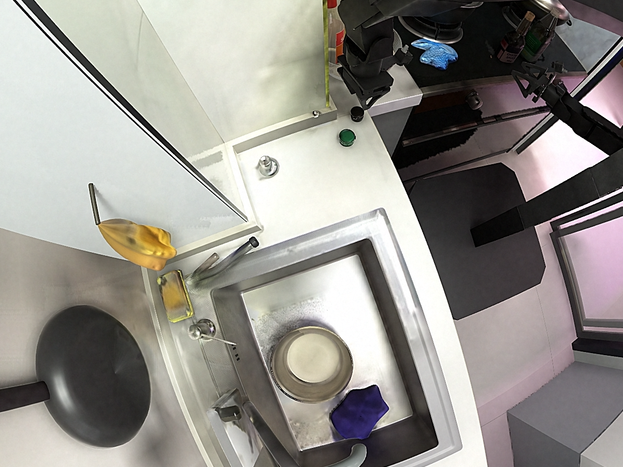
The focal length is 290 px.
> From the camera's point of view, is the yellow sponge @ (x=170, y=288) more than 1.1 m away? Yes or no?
no
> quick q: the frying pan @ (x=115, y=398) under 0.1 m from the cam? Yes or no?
no
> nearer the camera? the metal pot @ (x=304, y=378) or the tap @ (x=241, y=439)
The nearer one is the tap.
